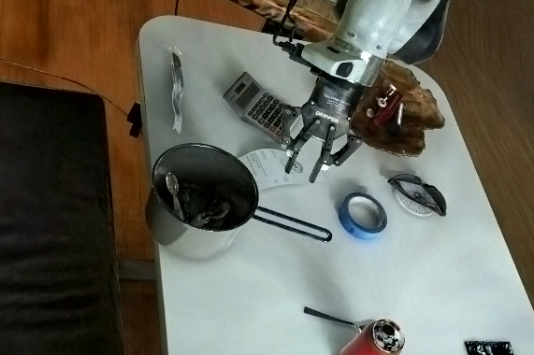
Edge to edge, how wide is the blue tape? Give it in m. 0.094
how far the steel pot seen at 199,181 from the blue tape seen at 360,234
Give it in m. 0.316
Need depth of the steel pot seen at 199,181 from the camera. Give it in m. 1.142
